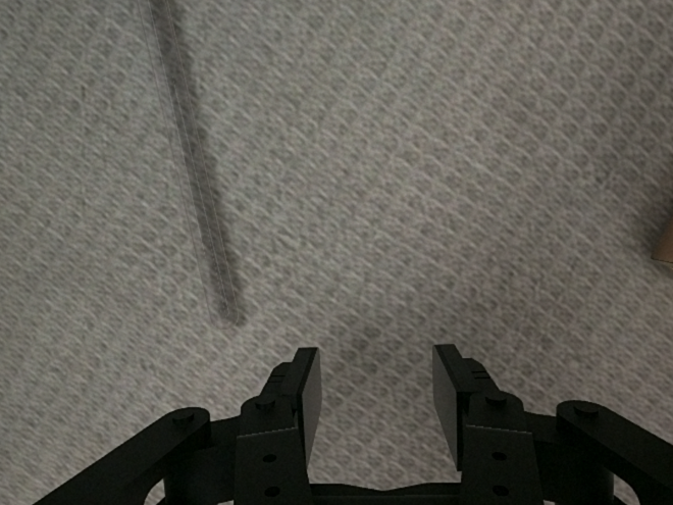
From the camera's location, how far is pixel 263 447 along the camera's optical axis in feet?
0.278

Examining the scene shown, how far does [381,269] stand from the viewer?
0.214 meters

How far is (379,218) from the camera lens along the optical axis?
0.693 ft

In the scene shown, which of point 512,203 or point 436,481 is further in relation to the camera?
point 436,481

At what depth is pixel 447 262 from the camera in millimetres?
212

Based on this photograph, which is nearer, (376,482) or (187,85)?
(187,85)

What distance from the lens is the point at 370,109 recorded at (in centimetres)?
20.5

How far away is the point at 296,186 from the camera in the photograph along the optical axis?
21.1 cm

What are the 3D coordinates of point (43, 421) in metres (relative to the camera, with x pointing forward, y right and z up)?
(0.234, -0.150, -0.086)

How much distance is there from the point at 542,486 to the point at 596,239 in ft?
0.467

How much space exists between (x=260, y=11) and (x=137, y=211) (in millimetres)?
110

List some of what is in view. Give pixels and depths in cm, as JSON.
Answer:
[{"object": "clear thin tube", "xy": [170, 89], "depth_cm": 19.5}]

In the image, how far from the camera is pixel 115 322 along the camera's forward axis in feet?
0.739

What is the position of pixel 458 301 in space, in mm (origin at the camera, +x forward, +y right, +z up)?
(214, 58, -23)

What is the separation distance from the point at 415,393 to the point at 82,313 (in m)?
0.169

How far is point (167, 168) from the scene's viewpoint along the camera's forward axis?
0.213 m

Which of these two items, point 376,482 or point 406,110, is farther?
point 376,482

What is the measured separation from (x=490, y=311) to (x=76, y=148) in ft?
0.695
